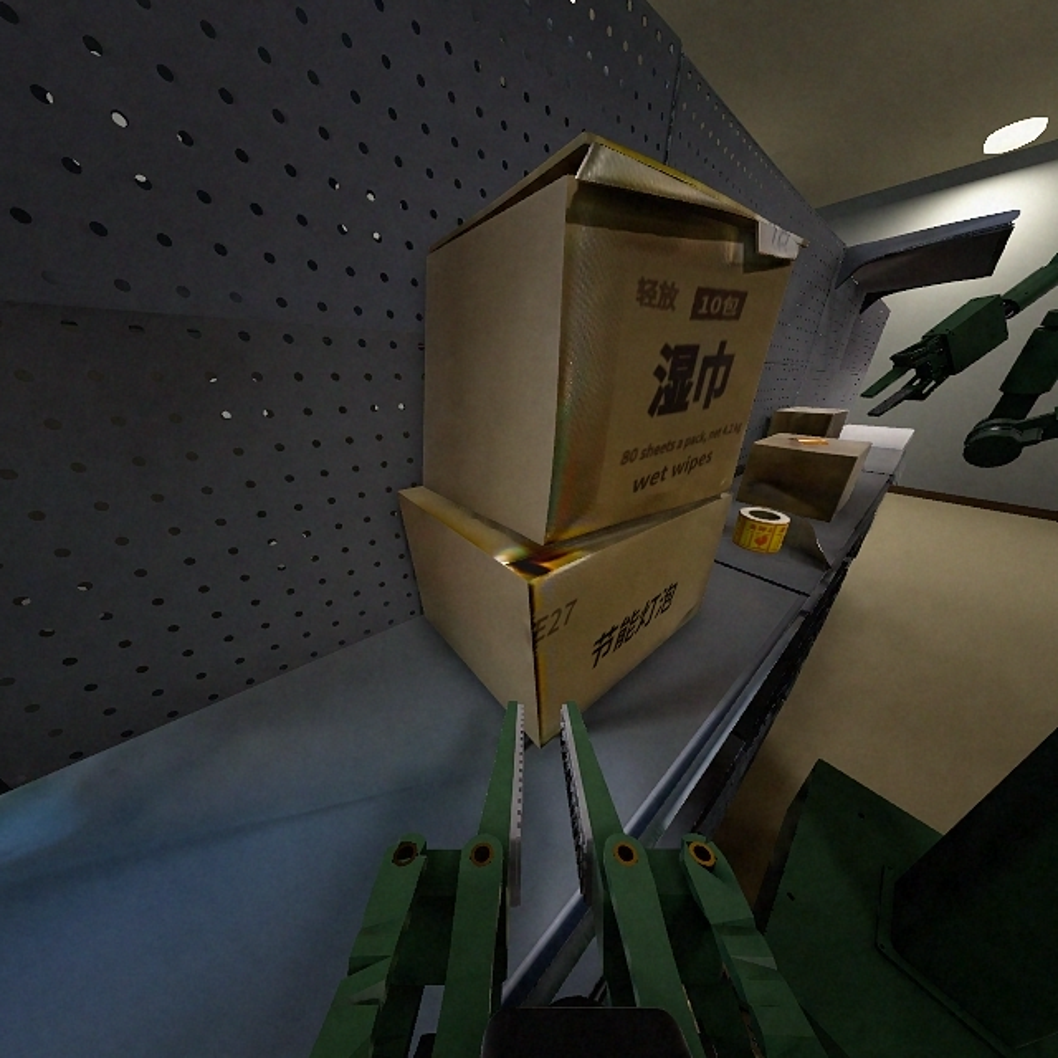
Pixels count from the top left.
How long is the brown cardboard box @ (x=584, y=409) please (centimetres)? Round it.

27 centimeters

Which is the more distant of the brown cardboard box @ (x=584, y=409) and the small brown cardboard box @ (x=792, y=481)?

the small brown cardboard box

